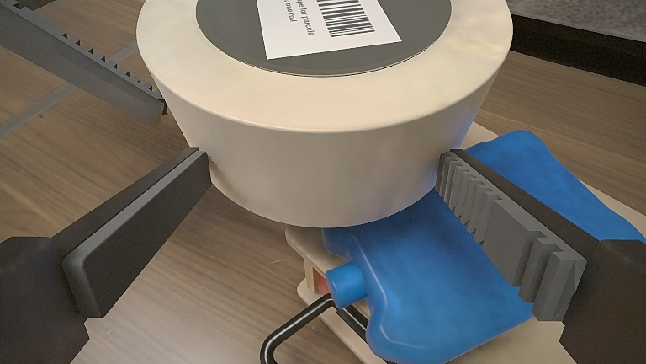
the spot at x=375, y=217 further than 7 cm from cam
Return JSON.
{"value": true}
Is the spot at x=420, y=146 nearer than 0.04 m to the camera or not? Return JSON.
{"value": false}
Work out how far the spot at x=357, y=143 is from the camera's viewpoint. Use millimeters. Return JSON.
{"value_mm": 74}
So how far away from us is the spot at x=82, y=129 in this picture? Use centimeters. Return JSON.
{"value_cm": 36.8}
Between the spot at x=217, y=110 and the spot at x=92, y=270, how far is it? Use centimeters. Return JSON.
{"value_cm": 4.1}
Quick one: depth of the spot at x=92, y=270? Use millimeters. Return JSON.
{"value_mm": 48}
